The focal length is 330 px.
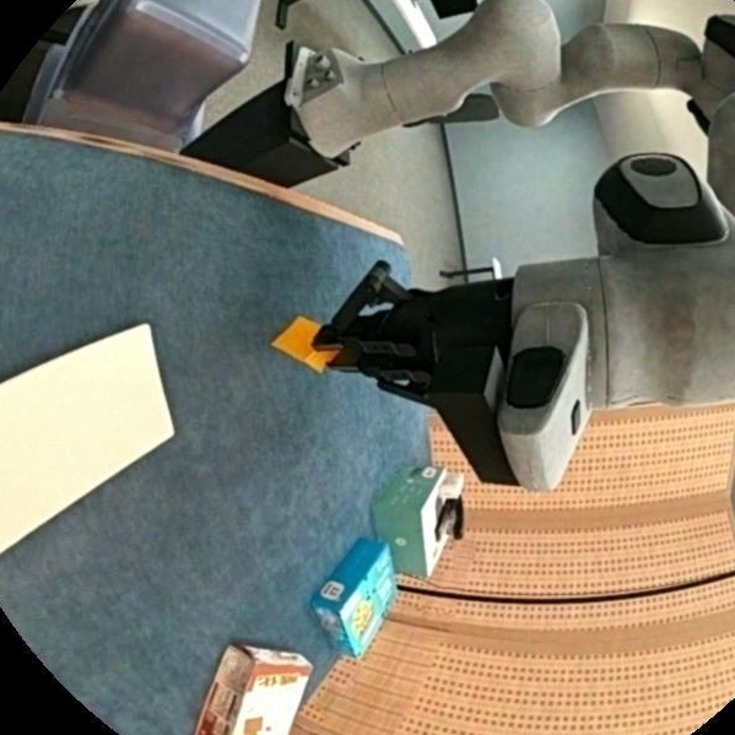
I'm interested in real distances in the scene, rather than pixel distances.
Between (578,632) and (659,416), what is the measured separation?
585 mm

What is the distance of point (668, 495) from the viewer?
0.592 meters

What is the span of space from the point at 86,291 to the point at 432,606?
0.942m

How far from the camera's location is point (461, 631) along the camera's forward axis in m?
0.621

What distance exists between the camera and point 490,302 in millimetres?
164

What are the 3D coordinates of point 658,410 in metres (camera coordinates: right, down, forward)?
(0.736, 0.124, 0.607)

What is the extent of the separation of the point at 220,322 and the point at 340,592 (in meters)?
0.388

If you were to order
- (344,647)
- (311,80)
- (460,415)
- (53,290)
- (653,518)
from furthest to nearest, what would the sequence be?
1. (653,518)
2. (344,647)
3. (311,80)
4. (53,290)
5. (460,415)

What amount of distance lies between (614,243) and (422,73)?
35.8cm

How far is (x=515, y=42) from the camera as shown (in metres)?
0.211

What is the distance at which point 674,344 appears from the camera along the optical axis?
0.325ft

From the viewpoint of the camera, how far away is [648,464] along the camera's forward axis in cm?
62.5

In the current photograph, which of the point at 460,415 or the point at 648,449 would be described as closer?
the point at 460,415

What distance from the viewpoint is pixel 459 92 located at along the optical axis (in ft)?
1.034

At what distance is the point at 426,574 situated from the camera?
0.542 metres

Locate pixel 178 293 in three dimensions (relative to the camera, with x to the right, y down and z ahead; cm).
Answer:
(-17.7, -6.5, 26.8)

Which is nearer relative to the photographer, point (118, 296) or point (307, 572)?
point (118, 296)
